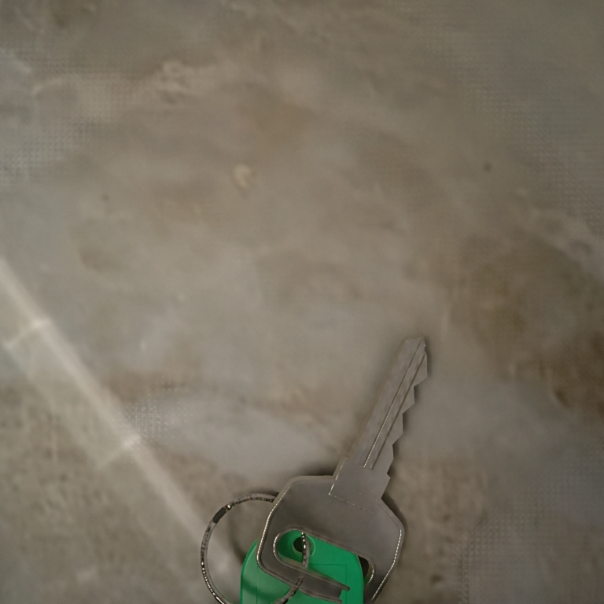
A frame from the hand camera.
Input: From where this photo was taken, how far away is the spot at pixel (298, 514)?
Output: around 8.9cm
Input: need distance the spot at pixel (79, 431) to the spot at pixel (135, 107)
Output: around 6.3cm
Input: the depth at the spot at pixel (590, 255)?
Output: around 9.7cm
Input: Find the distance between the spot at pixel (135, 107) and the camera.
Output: around 10.0cm
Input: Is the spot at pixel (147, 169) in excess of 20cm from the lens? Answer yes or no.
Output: no
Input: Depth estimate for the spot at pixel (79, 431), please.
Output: around 9.6cm
